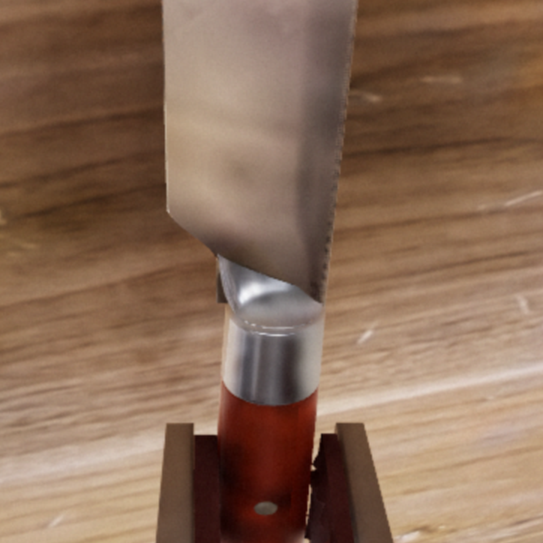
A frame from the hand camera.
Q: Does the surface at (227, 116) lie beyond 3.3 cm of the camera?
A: Yep
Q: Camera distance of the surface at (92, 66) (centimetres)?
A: Roughly 12.7 cm.
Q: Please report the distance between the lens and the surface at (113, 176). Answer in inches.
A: The surface at (113, 176) sits about 5.7 in away.
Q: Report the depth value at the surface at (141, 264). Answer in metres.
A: About 0.161 m.
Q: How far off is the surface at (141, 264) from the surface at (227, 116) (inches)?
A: About 3.4 in, straight-line.
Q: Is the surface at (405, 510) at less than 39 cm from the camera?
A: Yep
